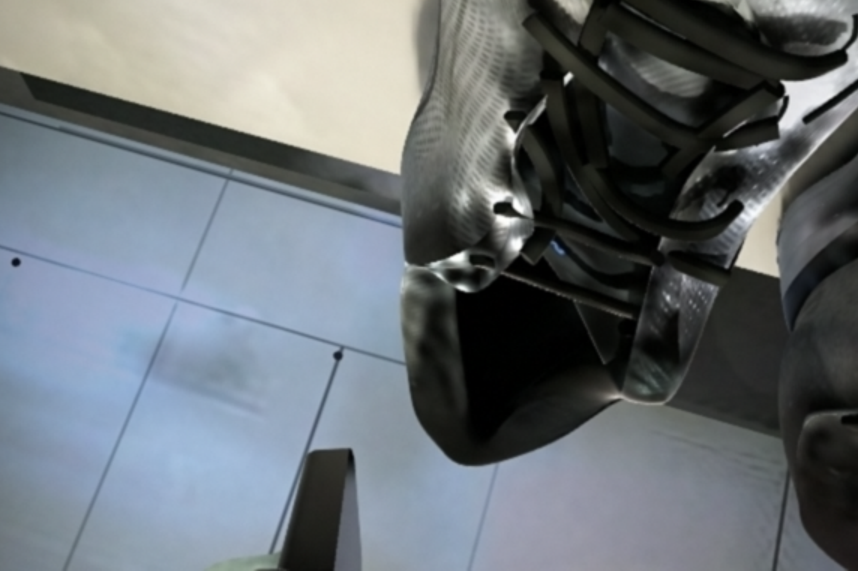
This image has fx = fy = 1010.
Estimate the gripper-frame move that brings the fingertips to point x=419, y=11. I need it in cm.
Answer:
You'd move 3.1cm left, 7.0cm up and 16.9cm forward.
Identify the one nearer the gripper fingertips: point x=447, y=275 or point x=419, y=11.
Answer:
The nearer one: point x=447, y=275.
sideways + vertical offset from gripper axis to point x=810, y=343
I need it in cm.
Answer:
It's 8.1cm right and 2.1cm down.
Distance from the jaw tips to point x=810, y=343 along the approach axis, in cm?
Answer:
Approximately 11.9cm.
